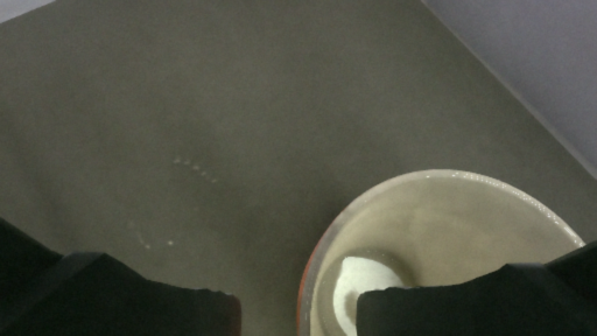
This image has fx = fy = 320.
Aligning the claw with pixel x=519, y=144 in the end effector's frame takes 146 mm to the right and 7 mm up.
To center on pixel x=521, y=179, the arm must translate right.
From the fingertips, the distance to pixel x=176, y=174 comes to 131 mm.
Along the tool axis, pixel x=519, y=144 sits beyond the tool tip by 132 mm.
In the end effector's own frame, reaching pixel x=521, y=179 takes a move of 142 mm to the right, 12 mm down and 117 mm forward.
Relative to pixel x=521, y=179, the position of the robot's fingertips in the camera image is lower.
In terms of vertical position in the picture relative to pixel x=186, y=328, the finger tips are further up.
